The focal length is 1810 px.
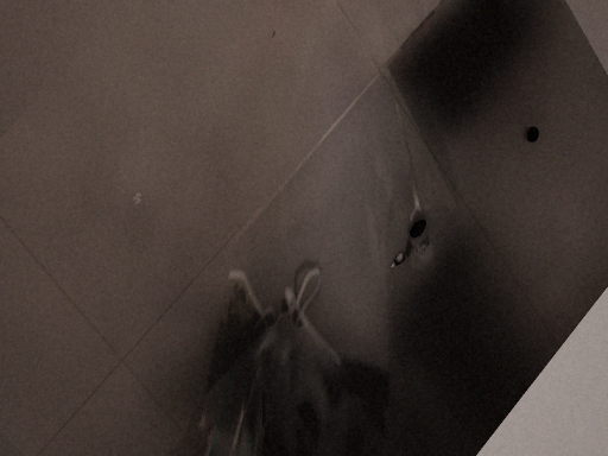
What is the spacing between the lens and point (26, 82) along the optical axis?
11.755ft

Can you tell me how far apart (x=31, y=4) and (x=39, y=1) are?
0.019 meters

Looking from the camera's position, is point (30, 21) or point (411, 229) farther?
point (411, 229)

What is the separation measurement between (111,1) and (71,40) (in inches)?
4.71

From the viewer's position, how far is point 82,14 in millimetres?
3637

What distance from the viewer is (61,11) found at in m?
3.606

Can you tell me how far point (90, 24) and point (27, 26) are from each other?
143 millimetres

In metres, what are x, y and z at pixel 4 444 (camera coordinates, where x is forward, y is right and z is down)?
(3.675, -0.610, 0.441)

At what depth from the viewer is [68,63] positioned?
11.921 ft

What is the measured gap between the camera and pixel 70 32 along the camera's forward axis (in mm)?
3626

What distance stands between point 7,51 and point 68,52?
0.136m

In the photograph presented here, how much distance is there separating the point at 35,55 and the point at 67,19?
0.100 m

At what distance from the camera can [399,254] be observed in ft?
13.929

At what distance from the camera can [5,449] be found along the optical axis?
144.84 inches

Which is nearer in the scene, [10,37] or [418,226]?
[10,37]

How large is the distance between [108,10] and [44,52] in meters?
0.170

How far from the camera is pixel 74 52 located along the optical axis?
143.24 inches

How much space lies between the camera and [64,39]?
3.621 metres

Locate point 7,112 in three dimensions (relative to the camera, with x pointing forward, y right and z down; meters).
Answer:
(3.567, -0.585, -0.229)

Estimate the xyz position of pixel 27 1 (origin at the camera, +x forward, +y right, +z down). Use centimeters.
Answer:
(355.8, -54.4, -44.5)

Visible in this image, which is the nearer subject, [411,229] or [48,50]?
[48,50]
